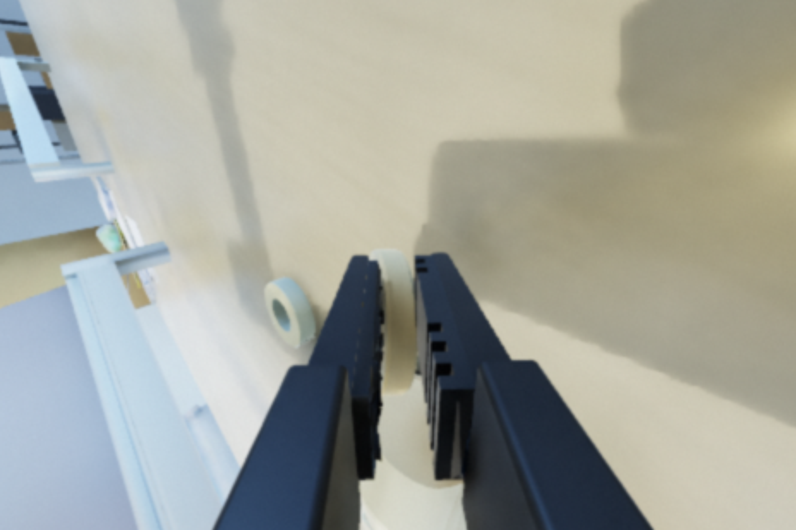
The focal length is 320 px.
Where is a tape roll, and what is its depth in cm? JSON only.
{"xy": [292, 304], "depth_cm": 19.5}
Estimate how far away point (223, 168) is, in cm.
23.9
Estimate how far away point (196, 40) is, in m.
0.20
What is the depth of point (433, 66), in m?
0.09
